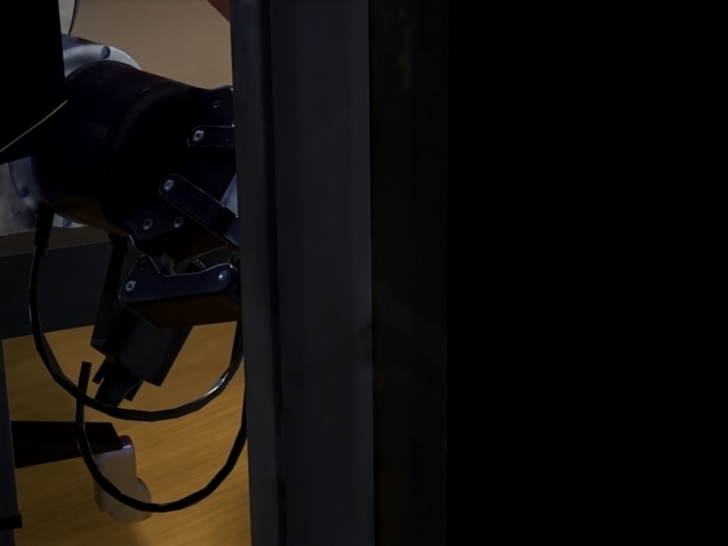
Prompt: the depth at the spot at pixel <212, 156>?
a: 34.2 in b: 21.9 in
Response: a

Prompt: Calculate the distance from the spot at pixel <212, 156> to the spot at pixel <87, 73>.
a: 1.9 in b: 8.7 in c: 5.2 in d: 3.1 in
Response: d

Prompt: distance from camera to the spot at pixel <205, 78>?
a: 61.3 in b: 91.7 in
Response: a

